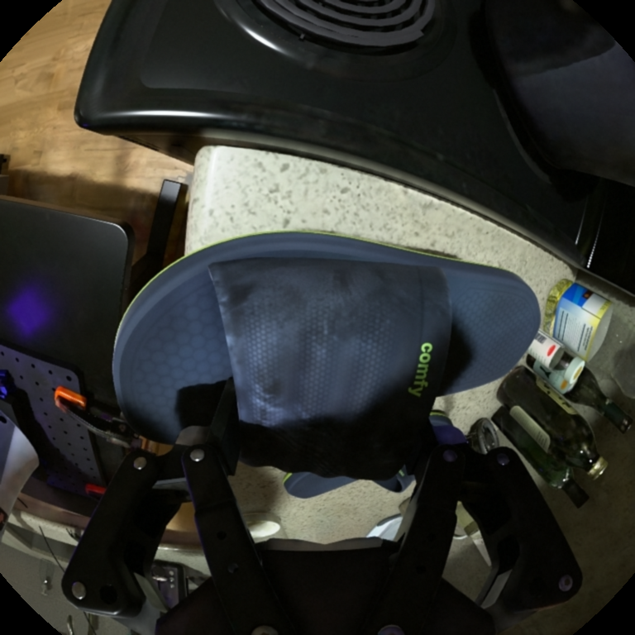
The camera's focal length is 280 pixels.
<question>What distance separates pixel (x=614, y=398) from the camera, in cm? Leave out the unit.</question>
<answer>27.1</answer>
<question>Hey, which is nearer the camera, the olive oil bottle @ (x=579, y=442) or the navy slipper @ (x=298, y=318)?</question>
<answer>navy slipper</answer>
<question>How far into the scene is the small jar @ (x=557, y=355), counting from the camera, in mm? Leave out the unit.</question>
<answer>306</answer>
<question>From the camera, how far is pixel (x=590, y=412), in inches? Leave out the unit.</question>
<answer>12.3</answer>
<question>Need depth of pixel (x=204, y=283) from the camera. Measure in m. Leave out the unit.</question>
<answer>0.102</answer>
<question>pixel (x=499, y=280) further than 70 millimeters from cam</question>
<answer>yes</answer>
